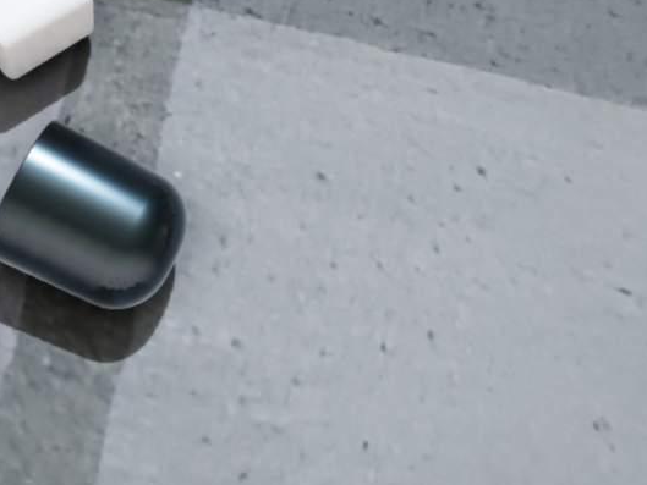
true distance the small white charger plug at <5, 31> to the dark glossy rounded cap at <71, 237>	5.5 centimeters.
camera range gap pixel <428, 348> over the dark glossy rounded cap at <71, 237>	5.2 centimeters.
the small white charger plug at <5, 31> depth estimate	18.7 centimeters.
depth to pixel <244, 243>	21.9 centimeters.
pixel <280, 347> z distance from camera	21.6 centimeters.
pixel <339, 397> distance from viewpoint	21.8 centimeters.
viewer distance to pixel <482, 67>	25.3 centimeters.
